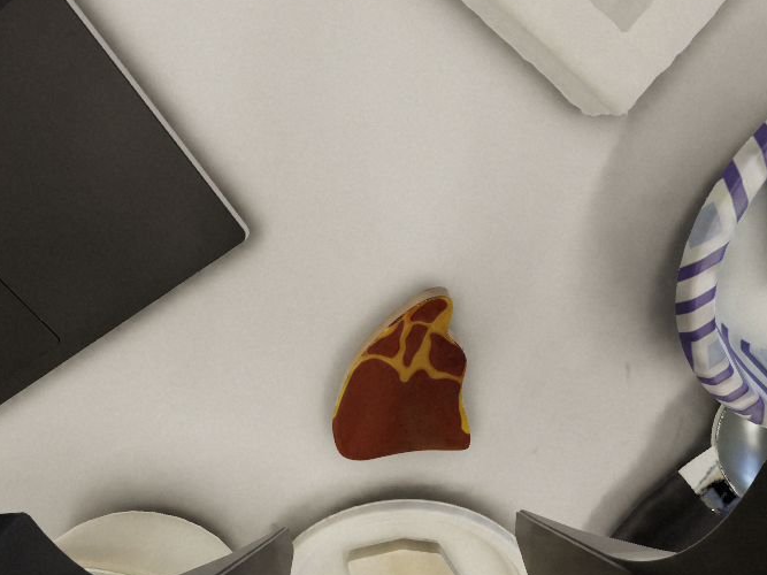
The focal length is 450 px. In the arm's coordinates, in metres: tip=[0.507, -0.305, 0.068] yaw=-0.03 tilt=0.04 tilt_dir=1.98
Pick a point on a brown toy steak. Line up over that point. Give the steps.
Brown toy steak: pixel (407, 396)
Where the gripper would land: (397, 411)
Gap right in the image: about 0.005 m
Gap up in the image: about 0.008 m
Image right, in the arm's axes = (cos(yaw), sin(yaw)) = (cos(-0.03), sin(-0.03)) = (1.000, -0.030)
Image up, in the arm's axes = (-sin(yaw), cos(yaw)) = (0.030, 1.000)
Move = gap right * image right + gap up * image up = 0.005 * (1.000, -0.030) + 0.008 * (0.030, 1.000) = (0.005, 0.008) m
Goal = tip + move = (0.507, -0.305) + (0.005, 0.008) = (0.512, -0.297) m
Distance to move = sqrt(0.005^2 + 0.008^2) = 0.009 m
Already lined up (within 0.02 m)? 0.009 < 0.02, so yes
